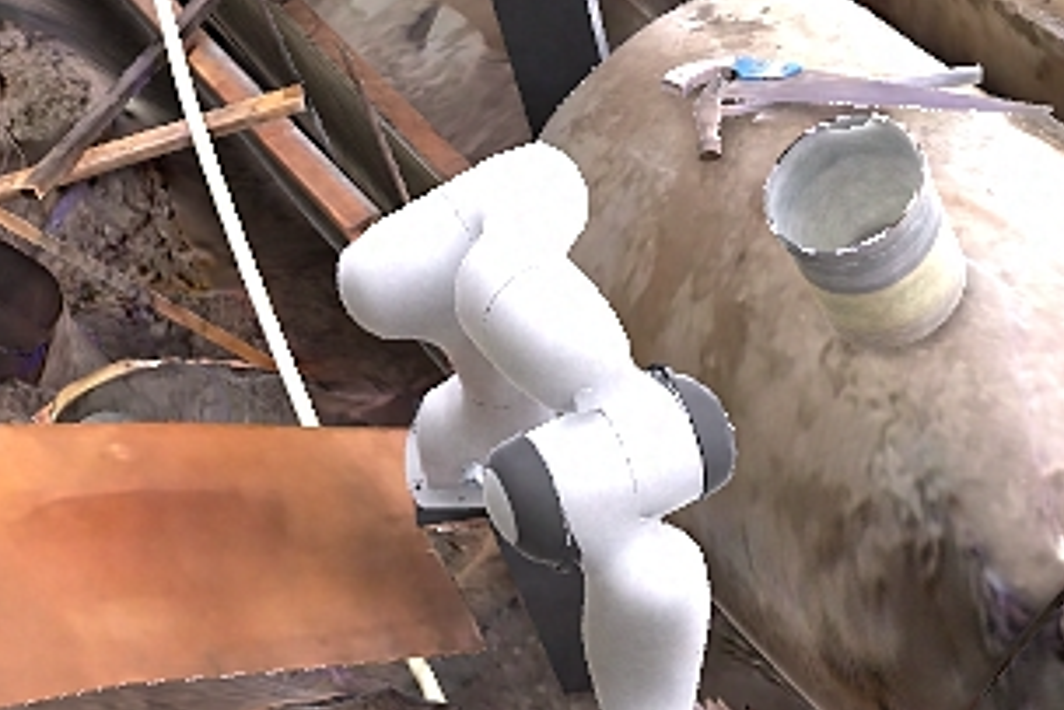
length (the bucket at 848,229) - 0.27 m
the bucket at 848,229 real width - 0.16 m
